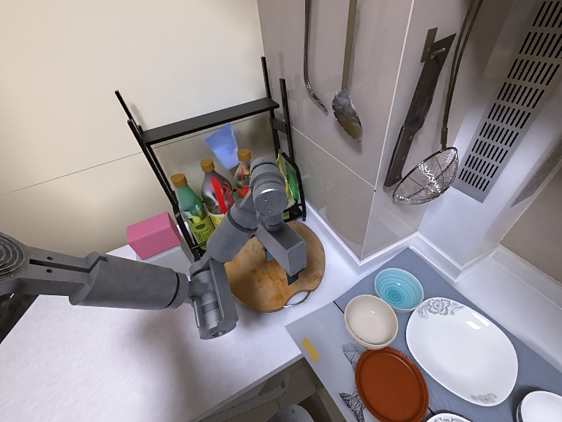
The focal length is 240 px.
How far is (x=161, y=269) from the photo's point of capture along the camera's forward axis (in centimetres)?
37.3

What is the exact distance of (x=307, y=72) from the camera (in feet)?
1.873

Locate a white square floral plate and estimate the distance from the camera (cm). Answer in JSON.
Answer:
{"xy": [439, 345], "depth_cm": 58.0}

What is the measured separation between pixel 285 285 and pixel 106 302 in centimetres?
48.7

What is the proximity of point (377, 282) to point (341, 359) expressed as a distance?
22.3 centimetres

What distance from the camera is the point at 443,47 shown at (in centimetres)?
36.0

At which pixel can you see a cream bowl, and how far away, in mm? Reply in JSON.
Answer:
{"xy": [377, 321], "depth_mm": 635}

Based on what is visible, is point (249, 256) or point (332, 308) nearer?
point (332, 308)

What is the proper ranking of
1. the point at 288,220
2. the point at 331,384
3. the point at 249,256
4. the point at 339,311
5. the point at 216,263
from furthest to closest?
1. the point at 288,220
2. the point at 249,256
3. the point at 339,311
4. the point at 331,384
5. the point at 216,263

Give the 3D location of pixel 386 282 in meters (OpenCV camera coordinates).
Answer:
(0.304, 0.205, 0.698)

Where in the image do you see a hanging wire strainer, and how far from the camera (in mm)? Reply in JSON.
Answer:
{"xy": [448, 102], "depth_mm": 417}

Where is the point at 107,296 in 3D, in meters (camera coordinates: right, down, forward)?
(-0.217, 0.106, 0.302)

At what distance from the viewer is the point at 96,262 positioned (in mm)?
310

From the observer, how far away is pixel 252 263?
791 mm

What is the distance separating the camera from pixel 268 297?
699 millimetres

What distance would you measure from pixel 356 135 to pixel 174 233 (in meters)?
0.540

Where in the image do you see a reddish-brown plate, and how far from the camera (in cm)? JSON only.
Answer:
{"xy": [377, 385], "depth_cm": 53.8}

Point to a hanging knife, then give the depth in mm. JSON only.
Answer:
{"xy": [428, 89], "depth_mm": 397}

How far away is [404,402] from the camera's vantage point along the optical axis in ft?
1.681

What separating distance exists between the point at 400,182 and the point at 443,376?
1.418 feet

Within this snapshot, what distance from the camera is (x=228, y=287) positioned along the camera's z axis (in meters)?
0.451

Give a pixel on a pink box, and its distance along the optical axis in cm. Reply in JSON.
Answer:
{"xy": [156, 229], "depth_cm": 66.0}

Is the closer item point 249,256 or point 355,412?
point 355,412
